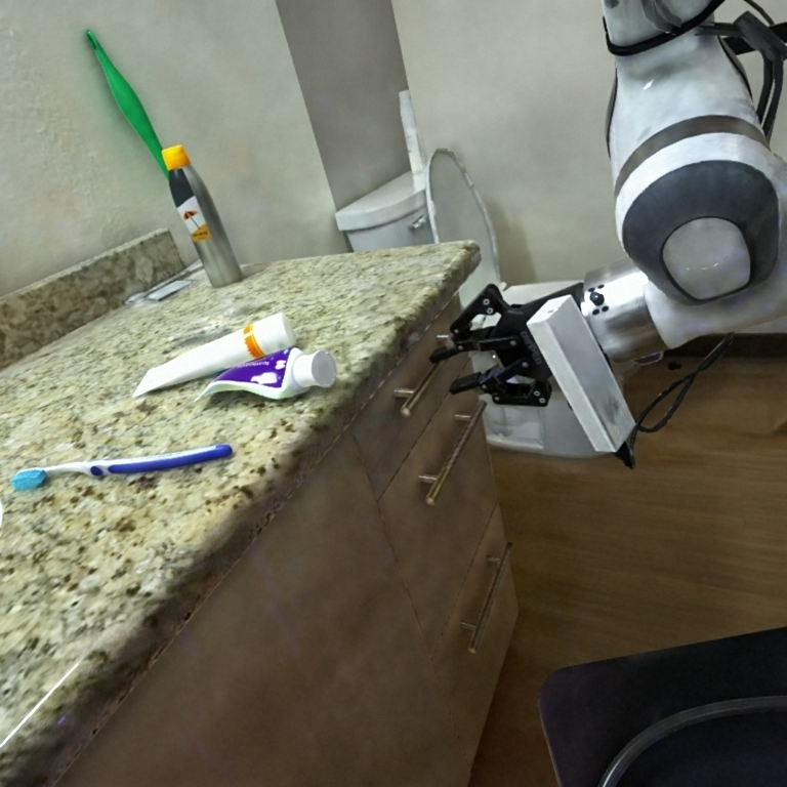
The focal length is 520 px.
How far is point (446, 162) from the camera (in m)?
1.370
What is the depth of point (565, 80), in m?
1.484
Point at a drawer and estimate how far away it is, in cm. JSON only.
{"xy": [447, 472], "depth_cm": 61.3}
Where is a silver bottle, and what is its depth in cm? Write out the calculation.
Location: (197, 211)
Edges: (188, 232), (220, 218)
Span in pixels = √((220 − 188)² + (232 − 218)²) = 35 px
Physical span ≈ 5.0 cm
Depth = focal length × physical span / span in pixels = 520 × 5.0 / 35 = 74.3 cm
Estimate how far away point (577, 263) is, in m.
1.756
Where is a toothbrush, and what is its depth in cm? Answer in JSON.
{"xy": [190, 457], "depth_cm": 37.2}
